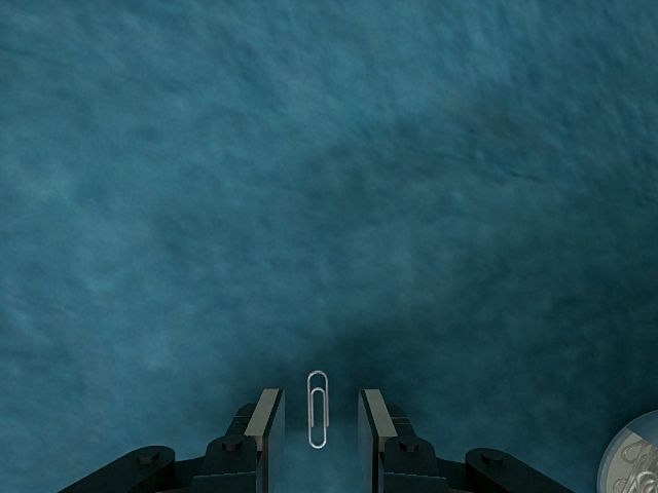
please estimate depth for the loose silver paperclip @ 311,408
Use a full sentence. The camera sees the loose silver paperclip @ 311,408 at a depth of 157 mm.
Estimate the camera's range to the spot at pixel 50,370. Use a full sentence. The picture puts the spot at pixel 50,370 at a depth of 156 mm.
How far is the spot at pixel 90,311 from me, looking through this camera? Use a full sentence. Judging by eye, the spot at pixel 90,311 is 156 mm from the camera.
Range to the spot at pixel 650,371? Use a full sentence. In camera coordinates, the spot at pixel 650,371 has a depth of 159 mm.
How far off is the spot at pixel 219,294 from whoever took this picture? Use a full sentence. The range from the camera to the spot at pixel 219,294 is 156 mm.
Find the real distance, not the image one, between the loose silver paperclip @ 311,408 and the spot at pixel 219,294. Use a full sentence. Taking depth into account, the loose silver paperclip @ 311,408 and the spot at pixel 219,294 are 53 mm apart.
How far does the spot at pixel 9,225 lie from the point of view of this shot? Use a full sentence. The camera sees the spot at pixel 9,225 at a depth of 154 mm.
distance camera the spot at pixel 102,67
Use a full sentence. The camera's distance to the spot at pixel 102,67 comes out to 152 mm.
